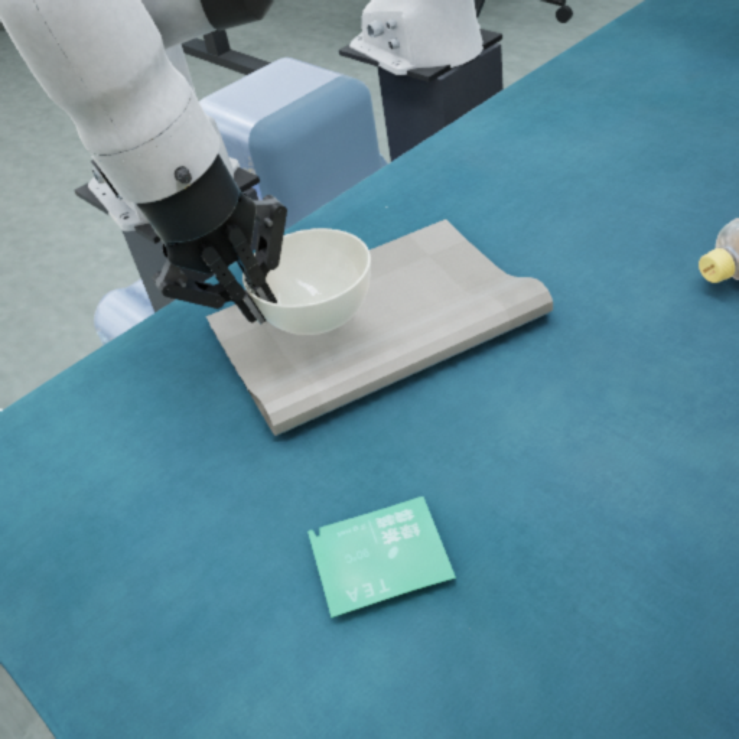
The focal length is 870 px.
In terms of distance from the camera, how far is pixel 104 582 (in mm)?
718

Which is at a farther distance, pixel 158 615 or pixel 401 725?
pixel 158 615

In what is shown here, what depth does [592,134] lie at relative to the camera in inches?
44.37

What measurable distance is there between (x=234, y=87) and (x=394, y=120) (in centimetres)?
27.6

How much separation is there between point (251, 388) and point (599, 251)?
40.4cm

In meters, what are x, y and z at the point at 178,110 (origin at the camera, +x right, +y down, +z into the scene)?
(-0.134, -0.181, 0.611)

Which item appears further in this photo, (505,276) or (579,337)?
(505,276)

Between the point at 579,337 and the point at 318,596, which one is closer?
the point at 318,596

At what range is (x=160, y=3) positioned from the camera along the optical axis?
24.25 inches

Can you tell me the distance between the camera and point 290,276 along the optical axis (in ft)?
2.776

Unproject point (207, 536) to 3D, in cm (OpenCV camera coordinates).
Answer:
(-13.7, 14.1, 73.8)

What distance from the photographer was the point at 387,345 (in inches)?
32.60

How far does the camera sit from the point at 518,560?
67.7cm

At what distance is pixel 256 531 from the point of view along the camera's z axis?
73.4 centimetres

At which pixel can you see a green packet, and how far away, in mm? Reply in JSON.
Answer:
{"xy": [370, 557], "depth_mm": 688}

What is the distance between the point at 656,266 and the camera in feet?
3.000

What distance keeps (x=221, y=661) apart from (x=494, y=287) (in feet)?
1.495

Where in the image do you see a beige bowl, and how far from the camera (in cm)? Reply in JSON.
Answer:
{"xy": [311, 277], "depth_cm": 85.0}

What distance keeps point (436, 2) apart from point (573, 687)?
3.326 feet
